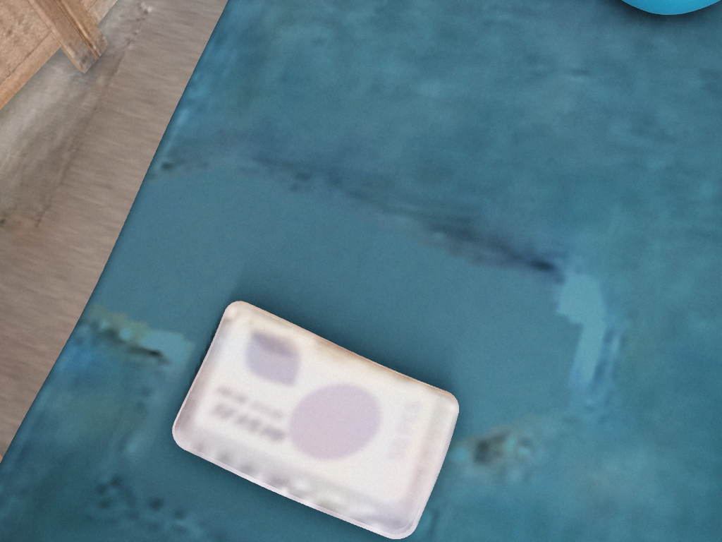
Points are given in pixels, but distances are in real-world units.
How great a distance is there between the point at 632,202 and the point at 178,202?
184 millimetres

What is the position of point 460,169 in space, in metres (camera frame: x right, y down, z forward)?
(0.041, -0.041, 0.305)

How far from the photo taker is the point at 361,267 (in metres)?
0.295

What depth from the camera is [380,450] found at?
0.806ft

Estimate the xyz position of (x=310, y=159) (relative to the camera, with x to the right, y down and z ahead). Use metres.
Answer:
(-0.021, -0.047, 0.313)

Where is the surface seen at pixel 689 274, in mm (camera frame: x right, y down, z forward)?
(124, 1, 282)

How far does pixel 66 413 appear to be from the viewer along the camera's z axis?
0.287 meters

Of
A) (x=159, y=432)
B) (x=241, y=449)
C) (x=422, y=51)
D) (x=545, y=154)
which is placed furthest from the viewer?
(x=422, y=51)

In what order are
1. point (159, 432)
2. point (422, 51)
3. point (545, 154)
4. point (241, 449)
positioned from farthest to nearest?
1. point (422, 51)
2. point (545, 154)
3. point (159, 432)
4. point (241, 449)

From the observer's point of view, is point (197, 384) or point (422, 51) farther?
point (422, 51)

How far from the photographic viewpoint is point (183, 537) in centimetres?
26.8

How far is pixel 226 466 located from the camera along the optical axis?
0.818 ft

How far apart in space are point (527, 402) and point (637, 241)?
0.252 feet

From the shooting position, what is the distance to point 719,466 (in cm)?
25.9

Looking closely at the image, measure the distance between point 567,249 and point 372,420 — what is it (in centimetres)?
10.4

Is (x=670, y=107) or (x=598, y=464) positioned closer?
(x=598, y=464)

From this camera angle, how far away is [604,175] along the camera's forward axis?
0.298 meters

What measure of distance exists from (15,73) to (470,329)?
1075mm

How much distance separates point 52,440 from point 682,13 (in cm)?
30.2

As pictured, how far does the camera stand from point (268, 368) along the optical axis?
0.848ft

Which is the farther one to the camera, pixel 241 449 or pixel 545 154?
pixel 545 154

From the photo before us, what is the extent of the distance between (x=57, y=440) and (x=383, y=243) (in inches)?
5.74

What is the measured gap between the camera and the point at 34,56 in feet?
3.777
